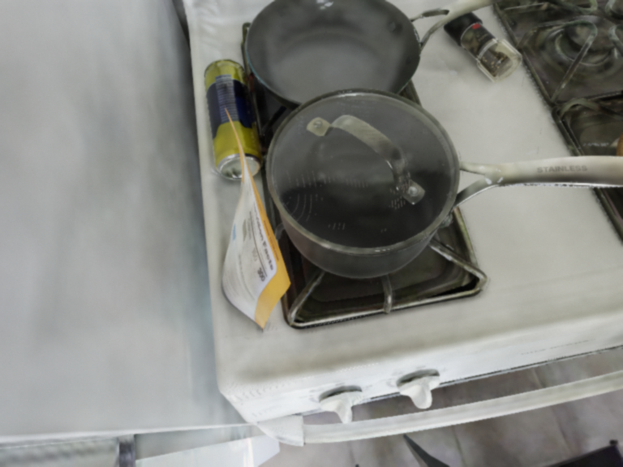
Q: What's the distance to the food pouch from the camera position?
A: 328 mm
Q: Work out how long the spice grinder jar located at <486, 49> is.
A: 87 mm
Q: check: width of the glass pot lid < 80 mm? True or false?
A: false
Q: Report the depth value at the spice grinder jar located at <486, 49>.
A: 536 mm
